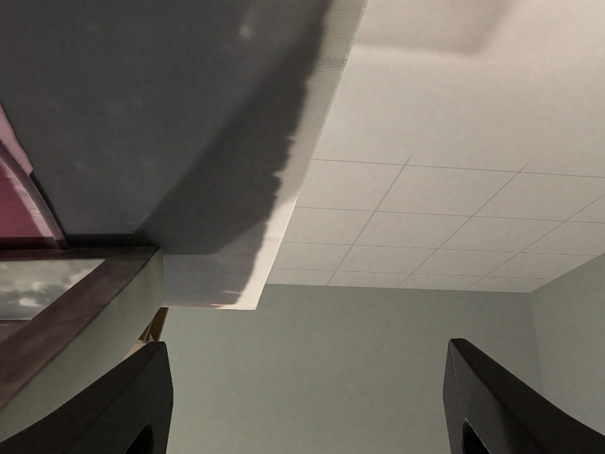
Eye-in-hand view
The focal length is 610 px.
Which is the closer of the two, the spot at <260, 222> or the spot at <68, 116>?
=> the spot at <68, 116>
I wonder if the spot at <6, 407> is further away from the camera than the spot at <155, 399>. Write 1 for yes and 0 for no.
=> 1
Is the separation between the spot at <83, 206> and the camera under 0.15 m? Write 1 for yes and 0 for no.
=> 0
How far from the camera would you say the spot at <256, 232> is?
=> approximately 0.394 m
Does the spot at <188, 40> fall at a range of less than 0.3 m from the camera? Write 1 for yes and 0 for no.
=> 1
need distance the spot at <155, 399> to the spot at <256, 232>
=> approximately 0.291 m
